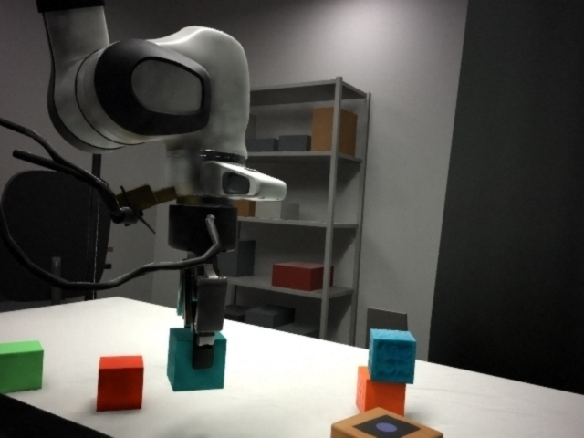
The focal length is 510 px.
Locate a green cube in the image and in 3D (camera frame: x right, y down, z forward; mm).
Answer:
(25,366), at (-357, 197, 690)

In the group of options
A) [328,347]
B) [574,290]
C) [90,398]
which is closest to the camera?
[90,398]

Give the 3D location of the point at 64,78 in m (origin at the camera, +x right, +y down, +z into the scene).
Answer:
(-0.233, -0.143, 0.527)

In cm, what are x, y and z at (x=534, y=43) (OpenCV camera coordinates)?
(54.8, -39.7, 115.9)

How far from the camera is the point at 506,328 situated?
46.35 inches

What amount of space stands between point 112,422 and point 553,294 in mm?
947

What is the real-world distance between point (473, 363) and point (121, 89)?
1.07 meters

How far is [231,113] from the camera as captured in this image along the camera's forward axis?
535mm

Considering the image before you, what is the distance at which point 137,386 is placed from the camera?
0.65 metres

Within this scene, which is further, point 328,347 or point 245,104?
point 328,347

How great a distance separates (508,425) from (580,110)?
0.75 meters

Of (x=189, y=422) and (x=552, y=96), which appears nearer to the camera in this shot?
(x=189, y=422)

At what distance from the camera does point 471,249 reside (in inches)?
48.54

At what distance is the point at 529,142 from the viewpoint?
116.0 centimetres

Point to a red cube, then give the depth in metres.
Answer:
(116,391), 0.644 metres

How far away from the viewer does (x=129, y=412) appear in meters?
0.64

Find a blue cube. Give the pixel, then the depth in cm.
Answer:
[388, 364], 65.0 cm

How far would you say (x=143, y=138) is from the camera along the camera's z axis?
1.608 feet

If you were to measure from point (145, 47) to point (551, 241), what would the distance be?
993 millimetres

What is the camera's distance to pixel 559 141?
113.0 centimetres

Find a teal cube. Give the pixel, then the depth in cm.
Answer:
[181,349], 53.6 cm
